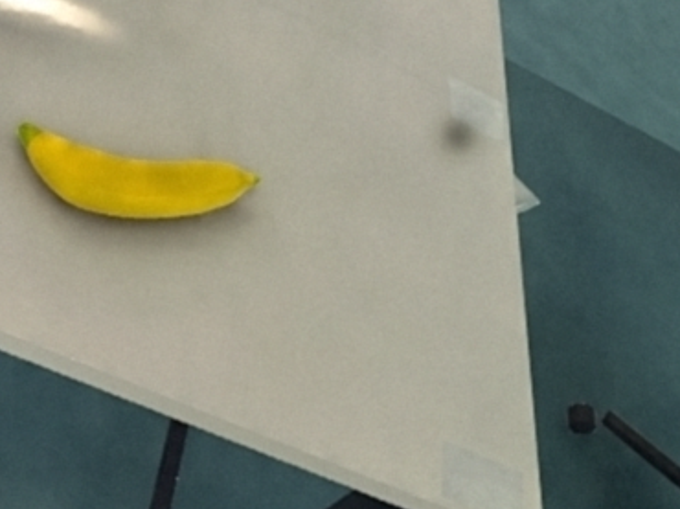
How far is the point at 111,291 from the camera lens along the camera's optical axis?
54.5 centimetres

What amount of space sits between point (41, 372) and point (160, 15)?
79.0cm

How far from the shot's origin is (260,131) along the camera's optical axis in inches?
27.23

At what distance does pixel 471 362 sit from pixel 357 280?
0.320 ft

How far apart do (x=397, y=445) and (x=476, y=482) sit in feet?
0.192

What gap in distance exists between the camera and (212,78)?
0.697 m

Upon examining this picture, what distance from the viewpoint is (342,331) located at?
62.4cm

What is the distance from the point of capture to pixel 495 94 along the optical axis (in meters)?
0.888

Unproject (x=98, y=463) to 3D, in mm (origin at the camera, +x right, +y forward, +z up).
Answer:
(-341, 1318, -296)

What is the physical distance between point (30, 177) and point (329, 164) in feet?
0.775

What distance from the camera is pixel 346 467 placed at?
1.854ft

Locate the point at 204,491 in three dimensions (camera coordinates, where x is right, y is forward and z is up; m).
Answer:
(-0.198, 1.385, -0.347)

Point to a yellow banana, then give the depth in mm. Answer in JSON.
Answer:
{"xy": [192, 182], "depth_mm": 583}

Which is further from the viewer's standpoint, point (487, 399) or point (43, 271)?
point (487, 399)

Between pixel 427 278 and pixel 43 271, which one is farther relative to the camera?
pixel 427 278

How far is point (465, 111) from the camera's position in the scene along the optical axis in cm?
84.7

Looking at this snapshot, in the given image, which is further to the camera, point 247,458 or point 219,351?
point 247,458

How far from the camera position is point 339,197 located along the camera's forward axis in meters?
0.696
